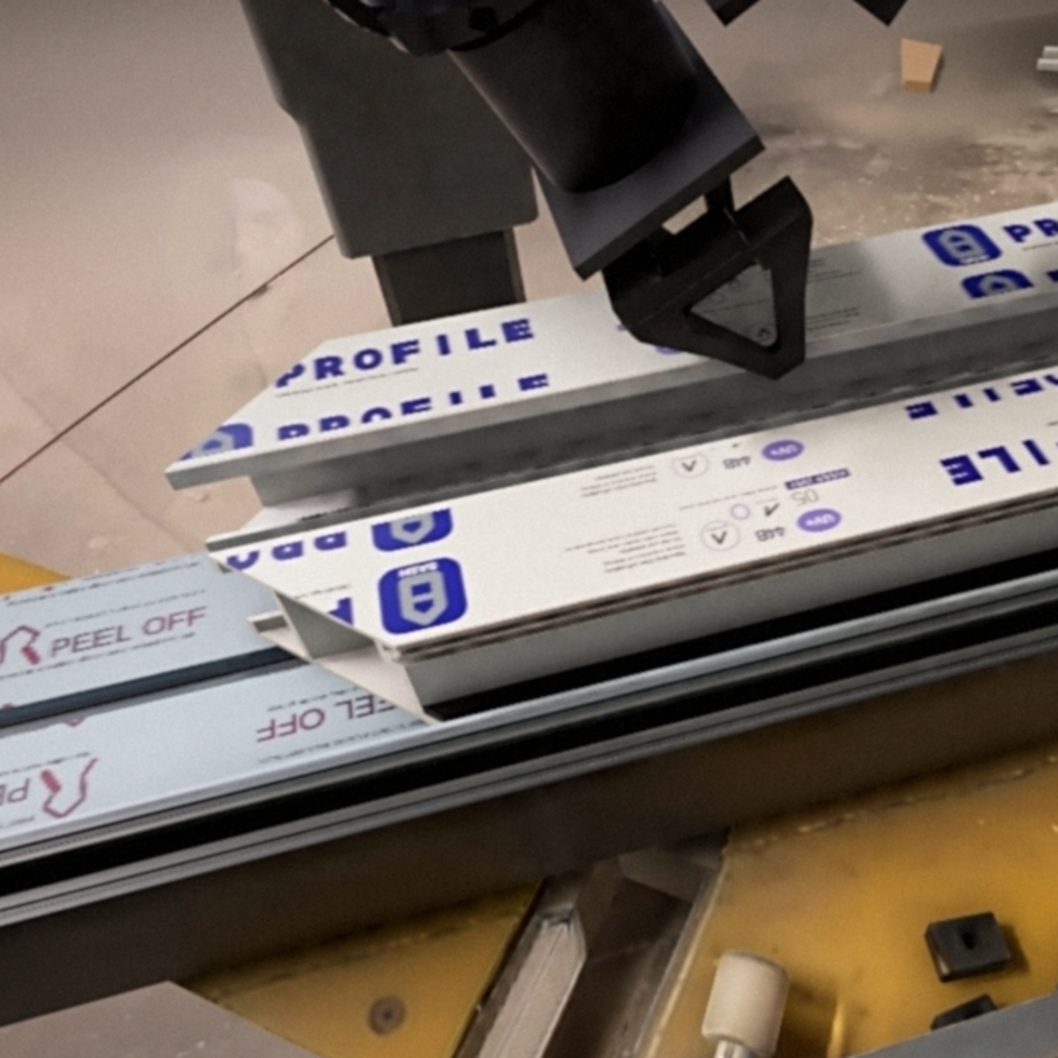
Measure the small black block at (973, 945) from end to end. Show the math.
Real span ≈ 2.3 cm
Endpoints: (929, 954), (1005, 939)
Span in the image = √((1005 - 929)² + (954 - 939)²) = 77 px
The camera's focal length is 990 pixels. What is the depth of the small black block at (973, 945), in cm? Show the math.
Distance from the camera = focal length × real span / span in the image = 990 × 2.3 / 77 = 29.6 cm
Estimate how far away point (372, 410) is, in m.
0.346
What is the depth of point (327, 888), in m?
0.290
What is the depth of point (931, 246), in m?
0.404
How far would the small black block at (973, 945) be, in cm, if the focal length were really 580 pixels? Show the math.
Distance from the camera = focal length × real span / span in the image = 580 × 2.3 / 77 = 17.3 cm
